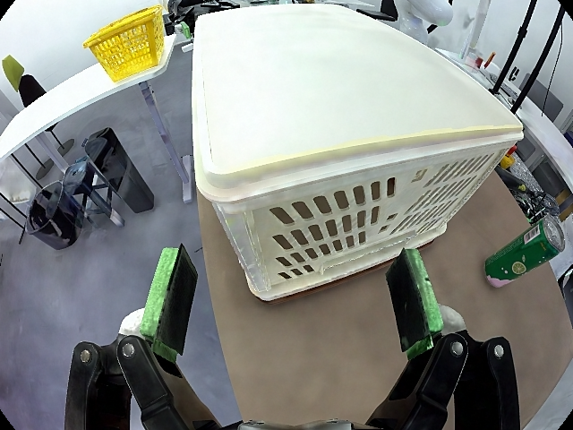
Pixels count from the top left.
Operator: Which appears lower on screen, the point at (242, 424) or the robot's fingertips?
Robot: the point at (242, 424)
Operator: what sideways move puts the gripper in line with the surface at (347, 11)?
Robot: 92 mm right
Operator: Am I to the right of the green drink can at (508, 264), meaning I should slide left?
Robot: no
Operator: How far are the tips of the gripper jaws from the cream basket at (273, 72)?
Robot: 100 mm
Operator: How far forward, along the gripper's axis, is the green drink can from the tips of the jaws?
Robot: 41 mm
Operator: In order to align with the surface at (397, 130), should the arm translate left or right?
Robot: right
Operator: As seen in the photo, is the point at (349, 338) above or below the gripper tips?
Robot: below
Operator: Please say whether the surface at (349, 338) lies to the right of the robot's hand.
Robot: yes
